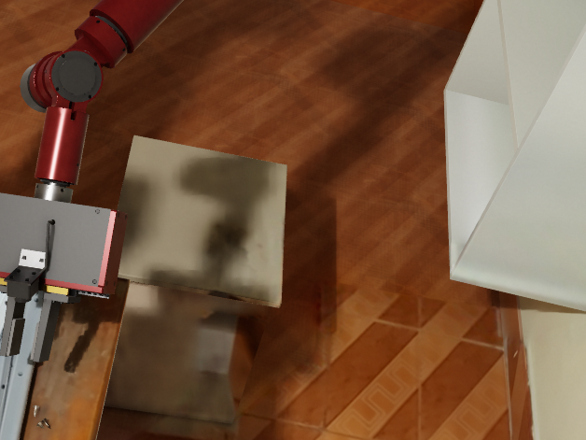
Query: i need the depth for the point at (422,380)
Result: Depth: 7.0 ft.
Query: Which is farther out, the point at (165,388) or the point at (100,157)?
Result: The point at (100,157).
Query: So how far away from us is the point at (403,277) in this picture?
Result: 7.6 ft, roughly.
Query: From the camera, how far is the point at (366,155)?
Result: The point at (366,155) sits about 8.5 ft away.
